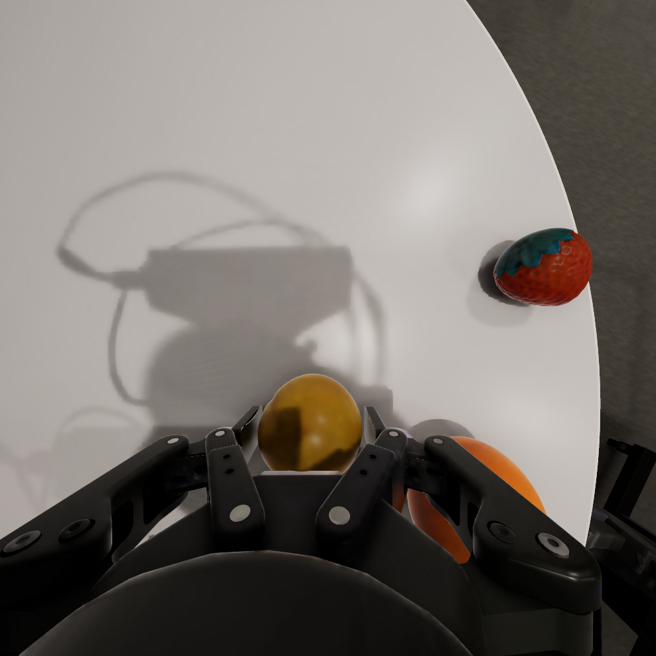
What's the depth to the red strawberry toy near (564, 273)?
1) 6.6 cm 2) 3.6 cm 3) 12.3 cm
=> 3)
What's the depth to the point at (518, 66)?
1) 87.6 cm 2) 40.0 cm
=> 1)
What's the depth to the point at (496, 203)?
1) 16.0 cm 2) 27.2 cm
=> 1)
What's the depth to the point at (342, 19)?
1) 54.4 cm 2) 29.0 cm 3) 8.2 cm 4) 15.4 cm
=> 4)
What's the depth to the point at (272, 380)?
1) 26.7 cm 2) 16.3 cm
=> 2)
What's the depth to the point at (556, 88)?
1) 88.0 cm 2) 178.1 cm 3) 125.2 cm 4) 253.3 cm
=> 1)
